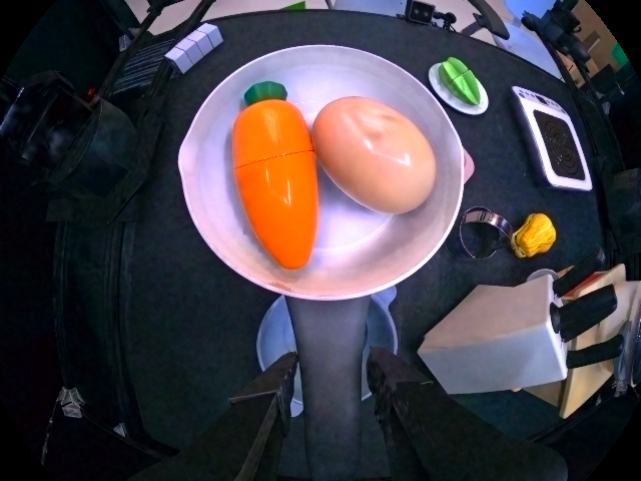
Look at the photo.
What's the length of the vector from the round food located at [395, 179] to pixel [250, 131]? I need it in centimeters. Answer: Estimated: 5.7 centimeters.
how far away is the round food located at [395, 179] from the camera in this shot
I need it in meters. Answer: Approximately 0.081 meters.
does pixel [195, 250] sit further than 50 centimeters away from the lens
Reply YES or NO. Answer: NO
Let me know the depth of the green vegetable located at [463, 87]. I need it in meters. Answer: Close to 0.245 meters.
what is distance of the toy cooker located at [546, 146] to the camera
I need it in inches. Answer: 9.1 inches.
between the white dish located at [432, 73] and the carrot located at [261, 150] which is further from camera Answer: I think the white dish.
